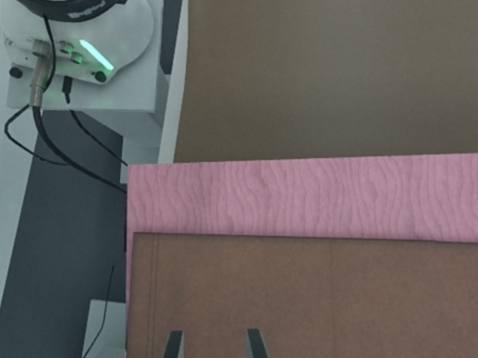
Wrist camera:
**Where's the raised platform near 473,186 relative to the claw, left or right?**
Right.

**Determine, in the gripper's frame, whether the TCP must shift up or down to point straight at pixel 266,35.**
Up.

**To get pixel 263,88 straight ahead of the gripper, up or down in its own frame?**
Up.

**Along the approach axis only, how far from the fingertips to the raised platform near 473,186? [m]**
0.075m.

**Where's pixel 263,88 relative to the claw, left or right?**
Right.

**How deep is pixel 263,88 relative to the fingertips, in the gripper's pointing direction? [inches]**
7.4in.

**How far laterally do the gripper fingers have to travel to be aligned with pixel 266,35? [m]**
0.062m right.

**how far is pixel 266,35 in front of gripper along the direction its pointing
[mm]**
190mm.

